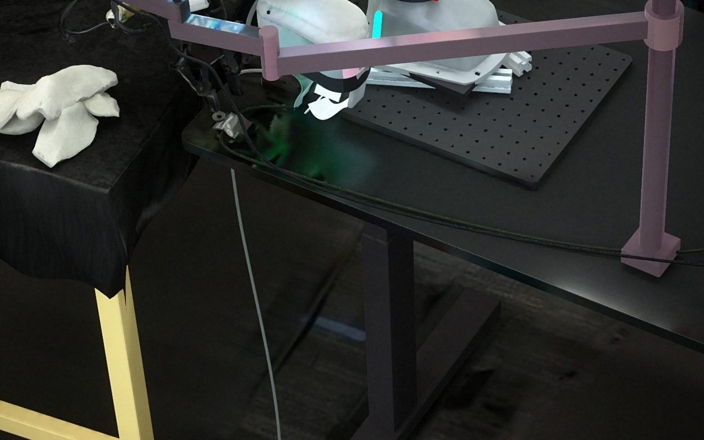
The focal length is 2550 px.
<question>Let me know the depth of the white cloth at (64, 100). (in m)</question>
<answer>3.57</answer>
<question>Let me know the depth of the point at (178, 16). (in m)</question>
<answer>3.12</answer>
<question>Let me know the depth of the point at (643, 264). (in m)</question>
<answer>3.40</answer>
<question>Let me know the depth of the point at (620, 146). (in m)</question>
<answer>3.59</answer>
<question>Let me know the depth of the point at (77, 143). (in m)</question>
<answer>3.58</answer>
<question>Let me know the depth of the point at (619, 65). (in m)</question>
<answer>3.69</answer>
<question>Estimate the camera's range to the point at (562, 129). (in m)</question>
<answer>3.60</answer>
<question>Where along the depth axis is the point at (527, 164), counting from the camera, in m?</question>
<answer>3.55</answer>
